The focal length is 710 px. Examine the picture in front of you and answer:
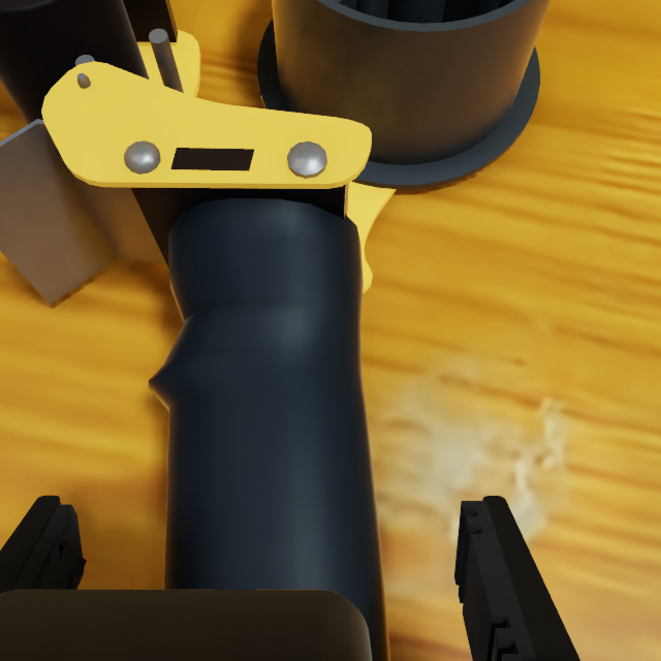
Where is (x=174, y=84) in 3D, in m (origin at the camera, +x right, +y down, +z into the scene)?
(-0.035, -0.056, 0.160)

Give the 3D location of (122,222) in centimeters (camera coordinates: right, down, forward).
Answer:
(-5.2, -2.7, 17.6)

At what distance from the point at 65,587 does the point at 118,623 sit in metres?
0.084

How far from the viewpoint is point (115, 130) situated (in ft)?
0.445

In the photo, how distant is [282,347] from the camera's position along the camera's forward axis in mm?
139

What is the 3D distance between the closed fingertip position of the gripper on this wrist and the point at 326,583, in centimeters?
1.5

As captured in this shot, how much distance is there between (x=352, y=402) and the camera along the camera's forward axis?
0.463 feet

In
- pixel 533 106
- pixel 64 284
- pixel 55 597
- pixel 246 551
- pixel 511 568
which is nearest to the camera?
pixel 55 597

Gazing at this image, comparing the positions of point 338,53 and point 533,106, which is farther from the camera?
point 533,106

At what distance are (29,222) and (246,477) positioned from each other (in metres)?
0.081

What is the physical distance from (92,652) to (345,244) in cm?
11.6

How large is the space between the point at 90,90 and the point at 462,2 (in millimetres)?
105

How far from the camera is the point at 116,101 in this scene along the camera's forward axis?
0.138 metres

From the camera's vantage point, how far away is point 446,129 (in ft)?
0.632

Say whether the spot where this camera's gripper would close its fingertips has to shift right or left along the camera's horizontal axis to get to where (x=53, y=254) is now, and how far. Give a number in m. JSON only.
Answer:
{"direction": "left", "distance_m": 0.060}

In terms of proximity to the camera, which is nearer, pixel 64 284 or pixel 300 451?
pixel 300 451

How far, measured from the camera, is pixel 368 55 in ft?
0.550

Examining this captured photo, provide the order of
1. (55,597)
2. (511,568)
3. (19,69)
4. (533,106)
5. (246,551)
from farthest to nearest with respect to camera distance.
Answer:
(533,106)
(19,69)
(246,551)
(511,568)
(55,597)

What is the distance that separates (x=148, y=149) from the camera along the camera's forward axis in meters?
0.131

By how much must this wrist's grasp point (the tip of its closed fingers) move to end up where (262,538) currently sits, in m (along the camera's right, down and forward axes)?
(-0.002, 0.003, 0.008)

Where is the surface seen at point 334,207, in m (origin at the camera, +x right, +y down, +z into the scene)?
(0.001, -0.024, 0.140)

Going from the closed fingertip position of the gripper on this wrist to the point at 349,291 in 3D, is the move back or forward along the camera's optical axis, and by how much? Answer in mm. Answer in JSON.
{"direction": "forward", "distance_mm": 29}

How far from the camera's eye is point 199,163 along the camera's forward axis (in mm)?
133

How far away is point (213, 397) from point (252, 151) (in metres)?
0.048

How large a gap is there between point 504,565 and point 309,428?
0.152ft

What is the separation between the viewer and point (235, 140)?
0.442 ft
